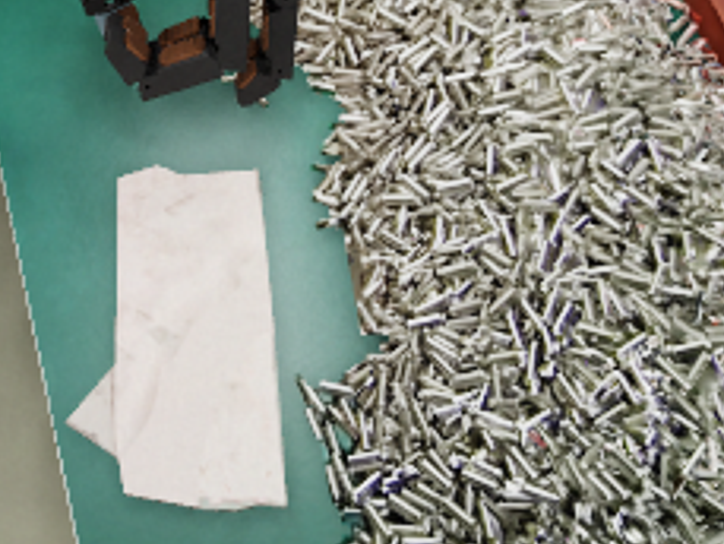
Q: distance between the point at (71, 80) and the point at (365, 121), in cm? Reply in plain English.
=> Measured point to point, the point at (71, 80) and the point at (365, 121) are 18.6 centimeters apart.
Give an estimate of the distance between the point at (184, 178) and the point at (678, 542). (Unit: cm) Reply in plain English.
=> distance from the point at (184, 178) to the point at (678, 542) is roughly 32.2 centimeters
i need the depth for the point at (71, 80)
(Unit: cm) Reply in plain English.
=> The depth of the point at (71, 80) is 66.6 centimeters.
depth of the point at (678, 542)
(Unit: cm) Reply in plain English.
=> The depth of the point at (678, 542) is 54.8 centimeters.
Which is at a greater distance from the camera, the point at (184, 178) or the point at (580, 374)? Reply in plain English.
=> Between the point at (184, 178) and the point at (580, 374), the object deeper in the scene is the point at (184, 178).
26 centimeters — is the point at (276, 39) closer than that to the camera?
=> no
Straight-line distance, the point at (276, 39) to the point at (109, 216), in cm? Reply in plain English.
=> The Euclidean distance from the point at (276, 39) to the point at (109, 216) measures 14.2 centimeters.
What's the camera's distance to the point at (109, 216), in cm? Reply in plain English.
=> From the lens, the point at (109, 216) is about 62.9 centimeters away.
